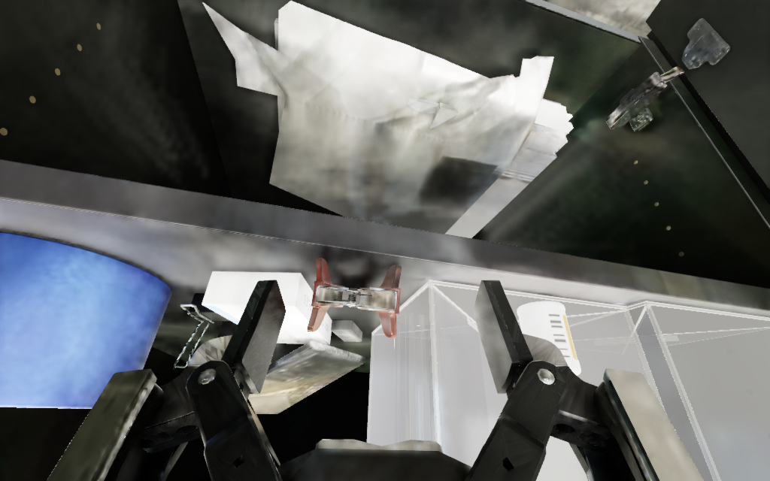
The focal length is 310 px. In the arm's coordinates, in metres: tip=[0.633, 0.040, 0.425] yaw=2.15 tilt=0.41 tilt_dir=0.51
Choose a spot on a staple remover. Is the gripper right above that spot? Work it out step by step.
Staple remover: at (377, 297)
Going straight down, the gripper lands: above the image
Gap right in the image ≈ -0.002 m
Gap up in the image ≈ -0.036 m
Image right, in the arm's axes = (cos(yaw), sin(yaw)) = (cos(2.15), sin(2.15)) = (-0.547, 0.837)
Image up, in the arm's axes = (-sin(yaw), cos(yaw)) = (-0.837, -0.547)
Move = gap right × image right + gap up × image up = -0.002 × (-0.547, 0.837) + (-0.036) × (-0.837, -0.547) = (0.031, 0.018) m
Target = tip + move = (0.633, 0.040) + (0.031, 0.018) = (0.664, 0.058) m
Length of the move = √(0.031² + 0.018²) = 0.036 m
Lined up (within 0.02 m)? 0.036 ≥ 0.02, so no
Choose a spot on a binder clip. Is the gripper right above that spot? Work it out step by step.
Binder clip: at (202, 313)
Going straight down, the gripper lands: above the image
Gap right in the image ≈ -0.126 m
Gap up in the image ≈ -0.081 m
Image right, in the arm's axes = (cos(yaw), sin(yaw)) = (cos(2.15), sin(2.15)) = (-0.547, 0.837)
Image up, in the arm's axes = (-sin(yaw), cos(yaw)) = (-0.837, -0.547)
Move = gap right × image right + gap up × image up = -0.126 × (-0.547, 0.837) + (-0.081) × (-0.837, -0.547) = (0.137, -0.061) m
Target = tip + move = (0.633, 0.040) + (0.137, -0.061) = (0.770, -0.021) m
Length of the move = √(0.137² + (-0.061)²) = 0.150 m
Lined up (within 0.02 m)? 0.150 ≥ 0.02, so no
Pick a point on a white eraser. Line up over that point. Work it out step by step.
White eraser: at (341, 327)
Going straight down, the gripper lands: above the image
Gap right in the image ≈ -0.036 m
Gap up in the image ≈ -0.140 m
Image right, in the arm's axes = (cos(yaw), sin(yaw)) = (cos(2.15), sin(2.15)) = (-0.547, 0.837)
Image up, in the arm's axes = (-sin(yaw), cos(yaw)) = (-0.837, -0.547)
Move = gap right × image right + gap up × image up = -0.036 × (-0.547, 0.837) + (-0.140) × (-0.837, -0.547) = (0.137, 0.046) m
Target = tip + move = (0.633, 0.040) + (0.137, 0.046) = (0.770, 0.086) m
Length of the move = √(0.137² + 0.046²) = 0.145 m
Lined up already (within 0.02 m)? 0.145 ≥ 0.02, so no
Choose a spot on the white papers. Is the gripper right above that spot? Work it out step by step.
White papers: at (353, 135)
Going straight down, the gripper lands: above the image
Gap right in the image ≈ -0.053 m
Gap up in the image ≈ -0.194 m
Image right, in the arm's axes = (cos(yaw), sin(yaw)) = (cos(2.15), sin(2.15)) = (-0.547, 0.837)
Image up, in the arm's axes = (-sin(yaw), cos(yaw)) = (-0.837, -0.547)
Move = gap right × image right + gap up × image up = -0.053 × (-0.547, 0.837) + (-0.194) × (-0.837, -0.547) = (0.191, 0.062) m
Target = tip + move = (0.633, 0.040) + (0.191, 0.062) = (0.824, 0.102) m
Length of the move = √(0.191² + 0.062²) = 0.201 m
Lined up (within 0.02 m)? 0.201 ≥ 0.02, so no
